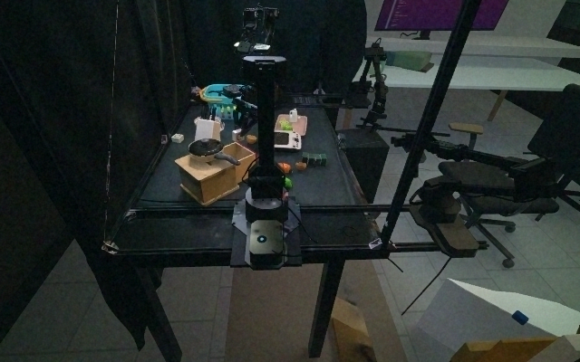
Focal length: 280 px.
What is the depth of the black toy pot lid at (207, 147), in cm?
90.4
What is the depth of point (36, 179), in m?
1.465
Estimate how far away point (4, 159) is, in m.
1.283
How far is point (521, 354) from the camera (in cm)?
59.1
